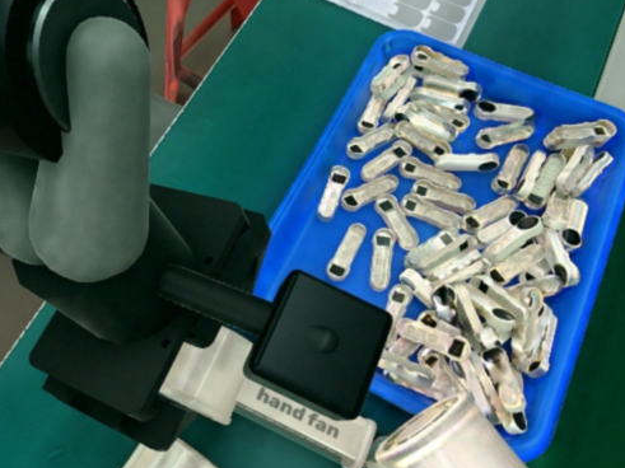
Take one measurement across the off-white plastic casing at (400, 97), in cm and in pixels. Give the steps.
True size ≈ 5.2 cm
Edge pixels: (382, 122), (415, 79)
Size in pixels = √((415 - 382)² + (122 - 79)²) = 54 px
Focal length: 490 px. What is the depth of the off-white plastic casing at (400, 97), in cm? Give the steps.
Depth = focal length × true size / size in pixels = 490 × 5.2 / 54 = 47.2 cm
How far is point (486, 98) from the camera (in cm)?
48.0
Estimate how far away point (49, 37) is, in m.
0.121
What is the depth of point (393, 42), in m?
0.480
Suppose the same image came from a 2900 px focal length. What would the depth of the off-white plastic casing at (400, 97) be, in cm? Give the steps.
Depth = focal length × true size / size in pixels = 2900 × 5.2 / 54 = 279.3 cm
